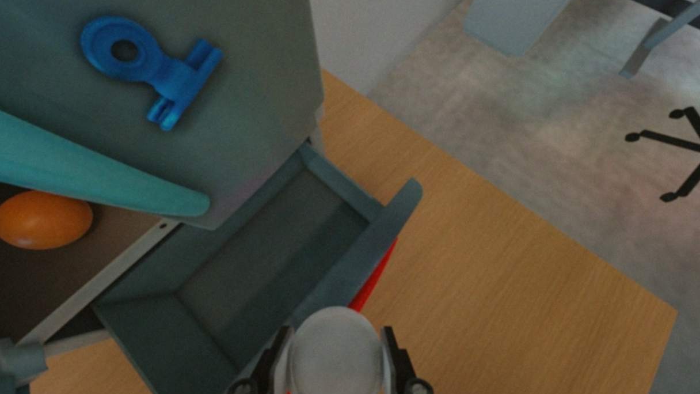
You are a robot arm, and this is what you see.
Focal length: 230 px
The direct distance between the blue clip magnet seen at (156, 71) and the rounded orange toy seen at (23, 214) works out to 18.5 cm.
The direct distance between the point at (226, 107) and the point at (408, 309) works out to 39.5 cm.
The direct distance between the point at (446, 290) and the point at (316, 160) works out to 31.5 cm.
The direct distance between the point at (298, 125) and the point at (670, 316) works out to 67.5 cm.
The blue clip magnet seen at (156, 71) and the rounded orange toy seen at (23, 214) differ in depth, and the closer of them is the blue clip magnet.
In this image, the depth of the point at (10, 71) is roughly 7.4 cm.
